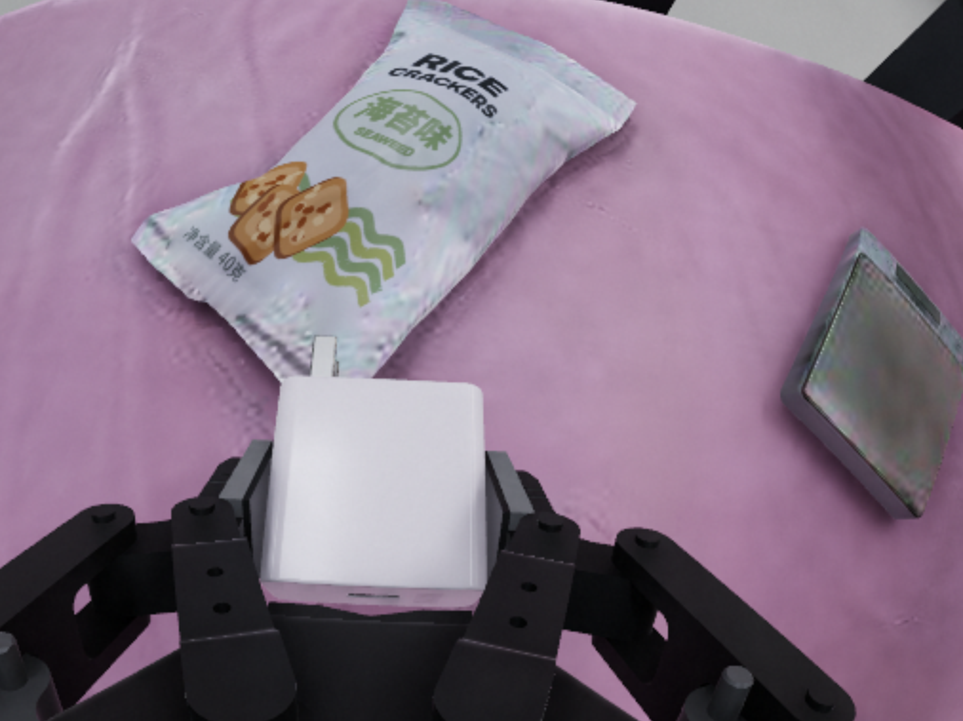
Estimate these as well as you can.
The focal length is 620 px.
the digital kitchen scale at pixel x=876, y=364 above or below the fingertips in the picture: above
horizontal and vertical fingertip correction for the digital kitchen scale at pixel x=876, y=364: 23.3 cm right, 1.6 cm up
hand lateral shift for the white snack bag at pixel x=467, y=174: 3.2 cm right
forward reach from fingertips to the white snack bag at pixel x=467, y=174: 9.6 cm
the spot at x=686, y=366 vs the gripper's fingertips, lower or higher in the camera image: higher
